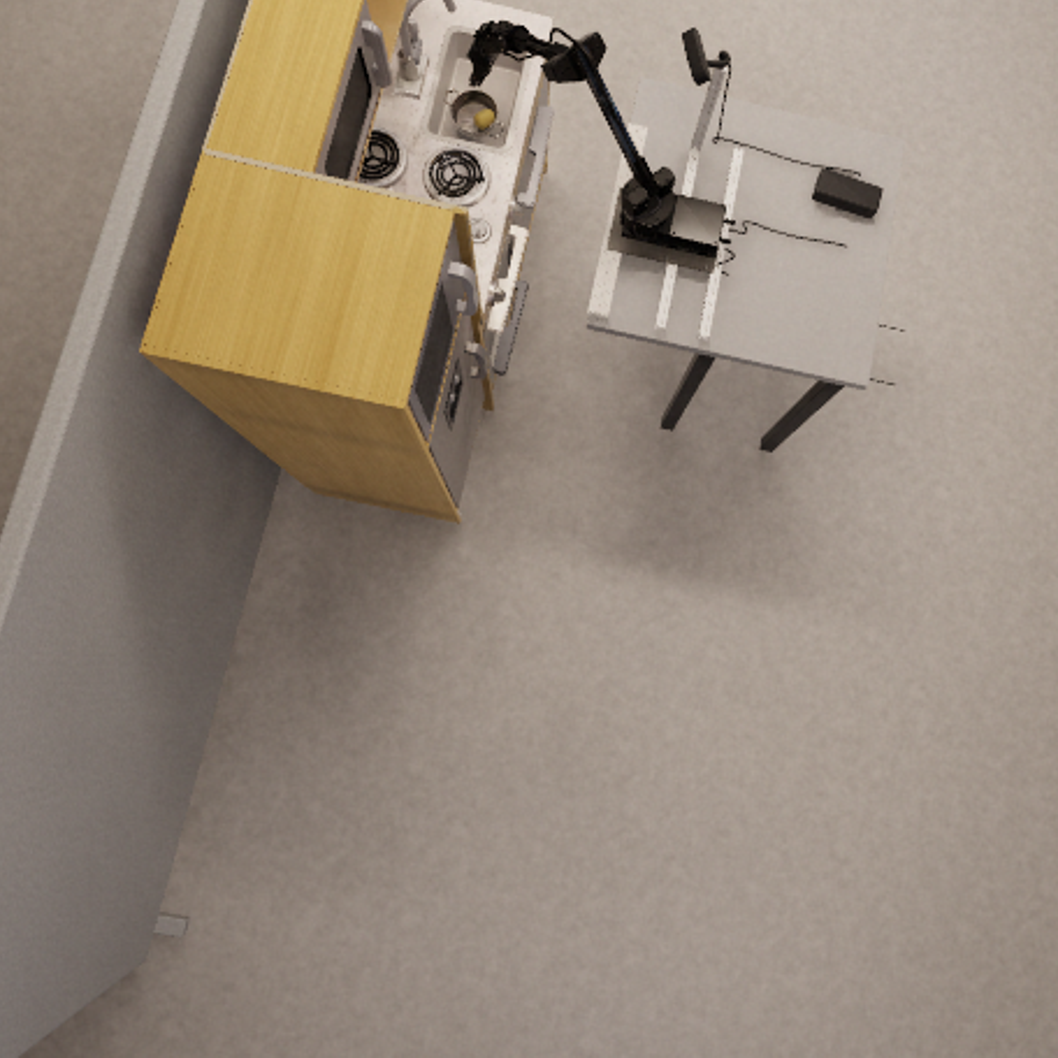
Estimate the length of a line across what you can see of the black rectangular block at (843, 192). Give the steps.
Actual span ≈ 13.2 cm
Edges: (815, 183), (879, 204)
Span in pixels = √((879 - 815)² + (204 - 183)²) = 67 px
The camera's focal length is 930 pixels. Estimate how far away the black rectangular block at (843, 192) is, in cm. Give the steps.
Distance = focal length × actual span / span in pixels = 930 × 13.2 / 67 = 183.2 cm
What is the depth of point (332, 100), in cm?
138.7
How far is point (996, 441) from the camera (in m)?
2.525
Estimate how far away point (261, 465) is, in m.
2.136
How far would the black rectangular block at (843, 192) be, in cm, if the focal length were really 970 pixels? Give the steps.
Distance = focal length × actual span / span in pixels = 970 × 13.2 / 67 = 191.1 cm
